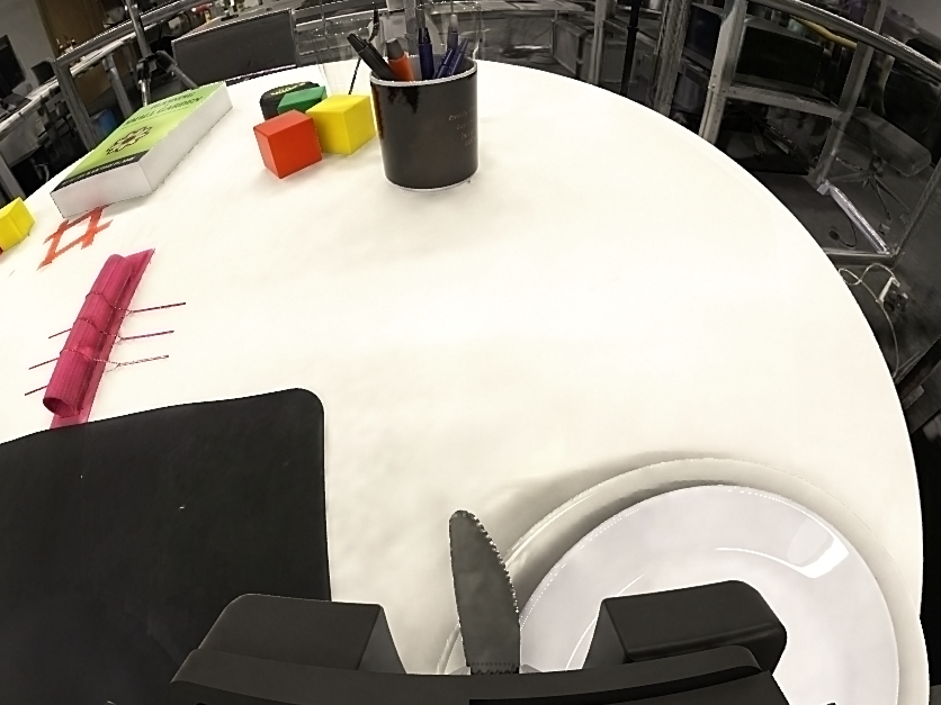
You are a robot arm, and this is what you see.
Quick one: lateral offset from the jaws to the black mug seen at 431,130? (in centimetres) I'd say 4.4 centimetres left.
Quick one: lateral offset from the jaws to the pink holder seen at 65,406? (in centimetres) I'd say 30.5 centimetres left.
Along the gripper's pointing direction, how far is the fingertip plane from the pink holder seen at 65,406? (in centimetres) 12.6 centimetres more.
Would a 50 centimetres advance of the TCP along its approach vector fall short of the black mug seen at 431,130? No.
